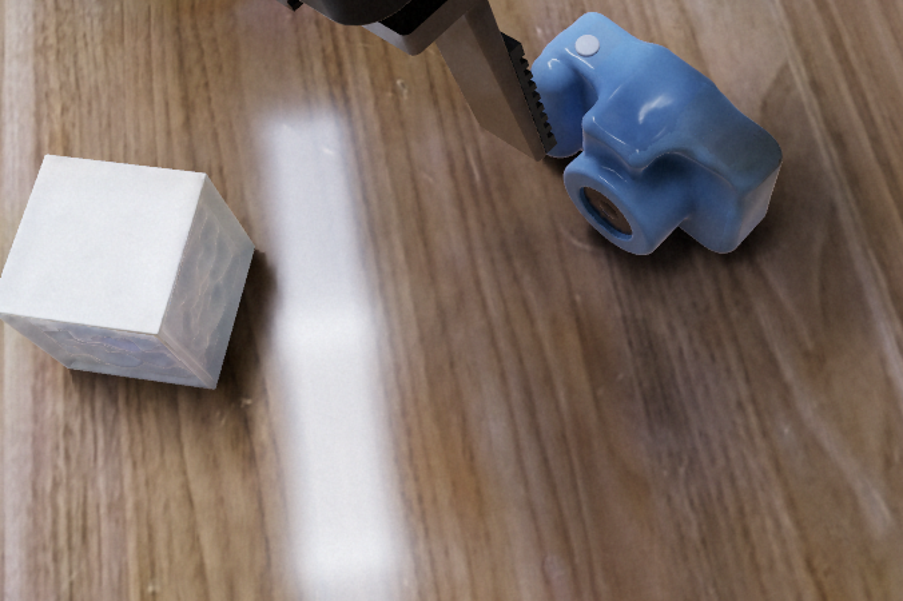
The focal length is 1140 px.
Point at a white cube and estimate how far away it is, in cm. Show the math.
Position in the image: (86, 278)
Opposite edges: (9, 252), (244, 286)
Size in the image = sqrt((244 - 9)^2 + (286 - 252)^2) = 237 px
Physical size ≈ 7.4 cm
Depth = focal length * physical size / size in the image = 1140 * 7.4 / 237 = 35.6 cm
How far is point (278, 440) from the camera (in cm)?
35.9
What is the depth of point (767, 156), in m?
0.330
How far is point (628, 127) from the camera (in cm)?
33.1
